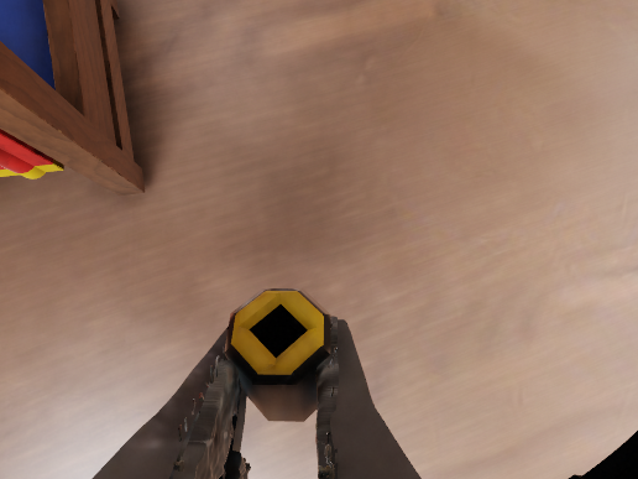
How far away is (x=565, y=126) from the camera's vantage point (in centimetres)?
23.3

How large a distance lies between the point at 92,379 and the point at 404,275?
6.14 inches

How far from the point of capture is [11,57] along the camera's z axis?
9.7 centimetres

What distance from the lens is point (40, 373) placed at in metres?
0.186

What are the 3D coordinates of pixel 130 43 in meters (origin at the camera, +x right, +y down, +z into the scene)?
(-0.090, -0.093, 0.205)

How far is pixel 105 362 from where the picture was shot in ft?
0.625

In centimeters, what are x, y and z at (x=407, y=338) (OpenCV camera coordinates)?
(4.6, 5.1, 21.0)

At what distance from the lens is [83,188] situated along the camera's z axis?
0.196 metres

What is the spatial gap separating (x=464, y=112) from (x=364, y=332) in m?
0.129

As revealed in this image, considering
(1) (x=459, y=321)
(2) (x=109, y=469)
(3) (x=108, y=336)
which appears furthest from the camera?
(1) (x=459, y=321)

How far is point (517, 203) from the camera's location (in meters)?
0.225

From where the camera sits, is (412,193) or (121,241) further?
(412,193)

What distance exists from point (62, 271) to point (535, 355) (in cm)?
24.0

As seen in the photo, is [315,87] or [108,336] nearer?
[108,336]

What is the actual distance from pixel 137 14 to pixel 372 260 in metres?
0.165

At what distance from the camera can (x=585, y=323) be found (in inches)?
8.82

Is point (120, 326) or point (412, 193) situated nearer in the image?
point (120, 326)

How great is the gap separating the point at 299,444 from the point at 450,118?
0.185m

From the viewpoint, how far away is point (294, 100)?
213 millimetres

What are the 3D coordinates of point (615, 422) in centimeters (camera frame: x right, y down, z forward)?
(16.3, 10.1, 22.1)

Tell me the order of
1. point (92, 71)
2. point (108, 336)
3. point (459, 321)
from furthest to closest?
point (459, 321) > point (108, 336) > point (92, 71)

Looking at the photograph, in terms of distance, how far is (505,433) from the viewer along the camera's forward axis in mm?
212

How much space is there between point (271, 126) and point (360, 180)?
0.052 metres
